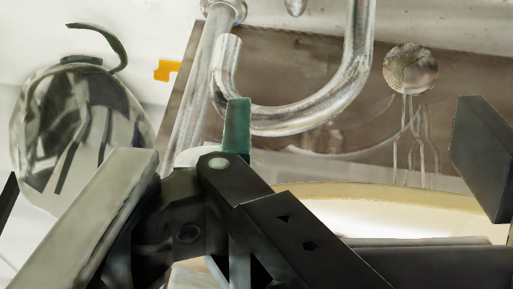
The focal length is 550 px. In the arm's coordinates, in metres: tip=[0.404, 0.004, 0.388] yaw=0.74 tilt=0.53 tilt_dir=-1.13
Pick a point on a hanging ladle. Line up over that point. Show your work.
Hanging ladle: at (410, 78)
Where the gripper would land: above the picture
Gap right in the picture ≈ 0.057 m
Gap up in the picture ≈ -0.173 m
Picture right, in the arm's axes = (cos(yaw), sin(yaw)) = (cos(0.74), sin(0.74)) = (0.738, 0.674)
Picture up, in the arm's axes = (-sin(yaw), cos(yaw)) = (-0.674, 0.738)
Move = gap right × picture right + gap up × picture up = 0.057 × (0.738, 0.674) + (-0.173) × (-0.674, 0.738) = (0.159, -0.089) m
New position = tip + move = (0.404, 0.004) + (0.159, -0.089) = (0.563, -0.085) m
Length of the move = √(0.159² + (-0.089)²) = 0.182 m
Already lined up (within 0.02 m)? 0.182 ≥ 0.02, so no
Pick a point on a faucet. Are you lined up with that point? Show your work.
Faucet: at (278, 118)
Where the gripper would land: above the picture
Gap right in the picture ≈ -0.028 m
Gap up in the picture ≈ -0.103 m
Picture right, in the arm's axes = (cos(yaw), sin(yaw)) = (cos(0.74), sin(0.74)) = (0.738, 0.674)
Picture up, in the arm's axes = (-sin(yaw), cos(yaw)) = (-0.674, 0.738)
Move = gap right × picture right + gap up × picture up = -0.028 × (0.738, 0.674) + (-0.103) × (-0.674, 0.738) = (0.049, -0.095) m
New position = tip + move = (0.404, 0.004) + (0.049, -0.095) = (0.453, -0.091) m
Length of the move = √(0.049² + (-0.095)²) = 0.107 m
Lined up (within 0.02 m)? 0.107 ≥ 0.02, so no
